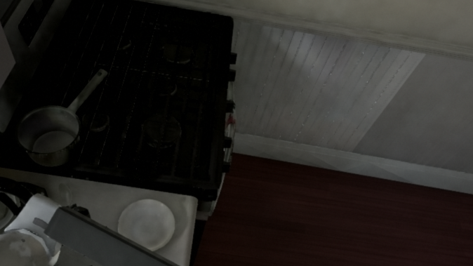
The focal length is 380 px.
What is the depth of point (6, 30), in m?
0.909
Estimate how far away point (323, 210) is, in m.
2.106
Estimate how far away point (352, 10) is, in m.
1.476
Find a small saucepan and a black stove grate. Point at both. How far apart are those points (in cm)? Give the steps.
Small saucepan: at (62, 128), depth ≈ 104.0 cm
Black stove grate: at (216, 162), depth ≈ 105.6 cm
Gap in the image plane ≈ 43.1 cm
Depth gap = 105.6 - 104.0 = 1.6 cm
Total distance = sqrt(gap in the image plane^2 + depth gap^2) = sqrt(43.1^2 + 1.6^2) = 43.1 cm
